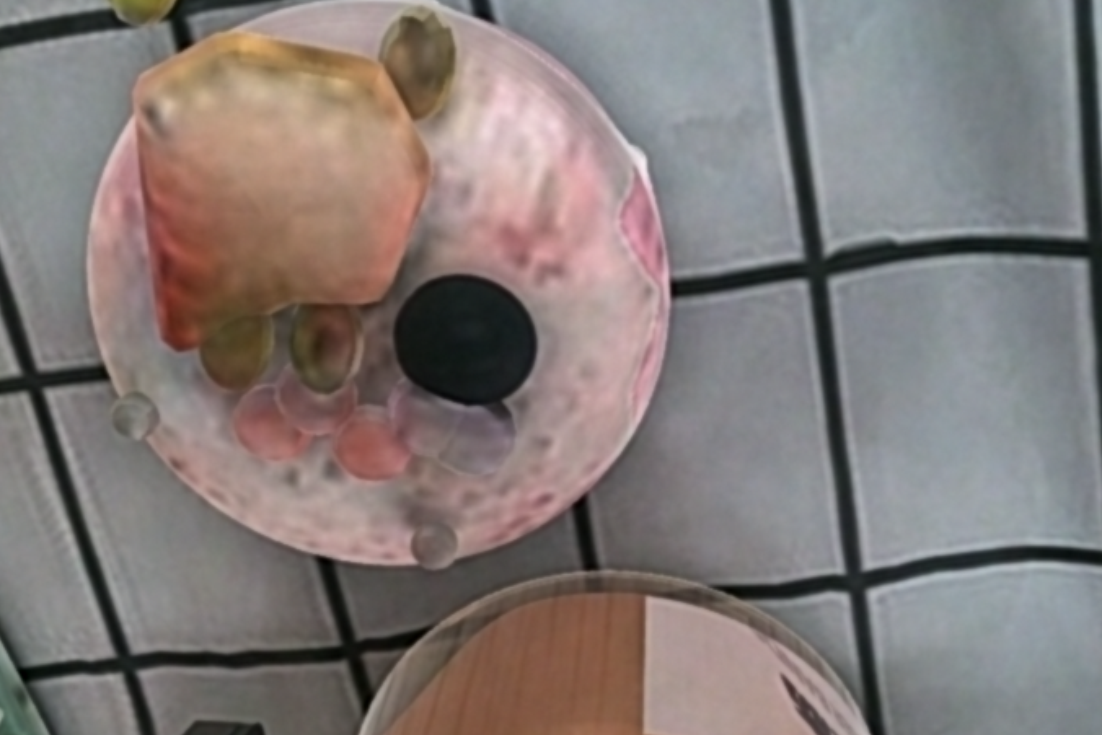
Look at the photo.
* **the round pink toy span across:** 2.6 inches
* **the round pink toy depth (from camera):** 4.9 inches
